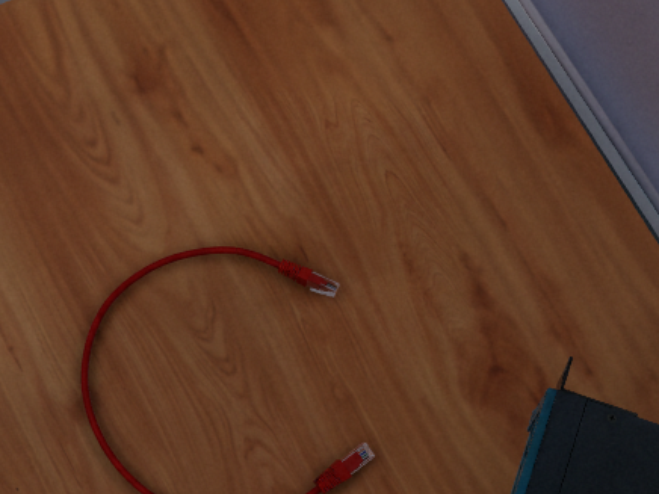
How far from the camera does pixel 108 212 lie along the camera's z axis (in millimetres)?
1335

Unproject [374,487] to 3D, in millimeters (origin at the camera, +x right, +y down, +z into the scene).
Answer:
(30, 163, 1268)

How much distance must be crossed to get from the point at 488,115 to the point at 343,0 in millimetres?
144

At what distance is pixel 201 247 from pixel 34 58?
0.657ft

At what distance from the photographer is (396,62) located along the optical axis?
140.6cm

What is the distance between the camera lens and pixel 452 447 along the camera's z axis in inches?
50.55

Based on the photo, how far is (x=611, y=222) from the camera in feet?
4.478

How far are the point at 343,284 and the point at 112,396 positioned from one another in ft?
0.604

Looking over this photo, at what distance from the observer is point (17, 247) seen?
1318 millimetres

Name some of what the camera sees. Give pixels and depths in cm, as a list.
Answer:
- red cable (129, 283): 130.7 cm

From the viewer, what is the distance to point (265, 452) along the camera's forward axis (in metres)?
1.271

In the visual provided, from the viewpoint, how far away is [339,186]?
1359 mm

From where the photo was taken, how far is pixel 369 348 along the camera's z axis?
1.309 metres

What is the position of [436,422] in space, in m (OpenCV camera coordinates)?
(0.073, 0.121, 1.291)
